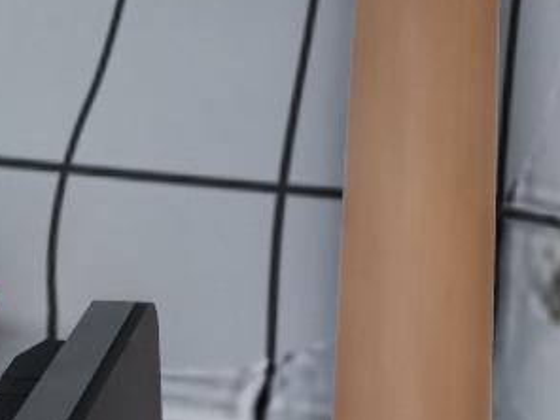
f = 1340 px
### Depth of the wooden stick at (432,245) from the viewer?
8.5 inches.

### What's the distance between point (388,328) and the wooden stick at (432,245)?
0.6 inches.

### What's the depth of point (394,373) in this frame?
8.3 inches.

